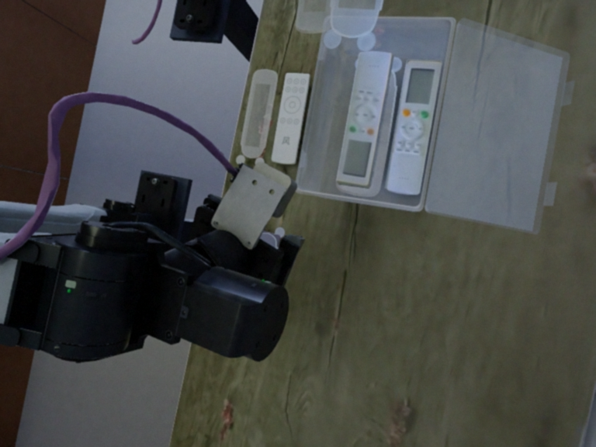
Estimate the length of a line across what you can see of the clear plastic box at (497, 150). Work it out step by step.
True span ≈ 25.2 cm
Edges: (485, 224), (518, 35)
Span in the image = sqrt((518 - 485)^2 + (224 - 35)^2) = 192 px
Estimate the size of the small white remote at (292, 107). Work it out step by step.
True span ≈ 14.9 cm
Edges: (283, 163), (298, 73)
Span in the image = sqrt((298 - 283)^2 + (163 - 73)^2) = 91 px
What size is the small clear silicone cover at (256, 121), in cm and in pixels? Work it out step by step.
True span ≈ 15.4 cm
Edges: (251, 158), (265, 69)
Span in the image = sqrt((265 - 251)^2 + (158 - 69)^2) = 90 px
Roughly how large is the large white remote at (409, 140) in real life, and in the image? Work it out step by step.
True span ≈ 20.0 cm
Edges: (401, 193), (424, 59)
Span in the image = sqrt((424 - 401)^2 + (193 - 59)^2) = 136 px
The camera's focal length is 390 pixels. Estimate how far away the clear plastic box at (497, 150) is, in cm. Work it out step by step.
Depth = focal length * true span / span in the image = 390 * 25.2 / 192 = 51.2 cm
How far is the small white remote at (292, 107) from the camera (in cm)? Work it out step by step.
Depth = focal length * true span / span in the image = 390 * 14.9 / 91 = 63.9 cm
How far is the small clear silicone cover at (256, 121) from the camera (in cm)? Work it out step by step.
Depth = focal length * true span / span in the image = 390 * 15.4 / 90 = 66.7 cm
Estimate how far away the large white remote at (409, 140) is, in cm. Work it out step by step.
Depth = focal length * true span / span in the image = 390 * 20.0 / 136 = 57.4 cm
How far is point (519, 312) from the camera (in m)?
0.542
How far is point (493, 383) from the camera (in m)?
0.546
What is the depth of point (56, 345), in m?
0.234
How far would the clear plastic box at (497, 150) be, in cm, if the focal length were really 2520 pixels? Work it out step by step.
Depth = focal length * true span / span in the image = 2520 * 25.2 / 192 = 330.8 cm
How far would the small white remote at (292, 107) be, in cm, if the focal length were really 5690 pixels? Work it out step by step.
Depth = focal length * true span / span in the image = 5690 * 14.9 / 91 = 931.7 cm
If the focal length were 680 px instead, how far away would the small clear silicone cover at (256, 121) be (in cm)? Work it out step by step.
Depth = focal length * true span / span in the image = 680 * 15.4 / 90 = 116.4 cm
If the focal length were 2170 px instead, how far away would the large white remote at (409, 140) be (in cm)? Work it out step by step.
Depth = focal length * true span / span in the image = 2170 * 20.0 / 136 = 319.1 cm
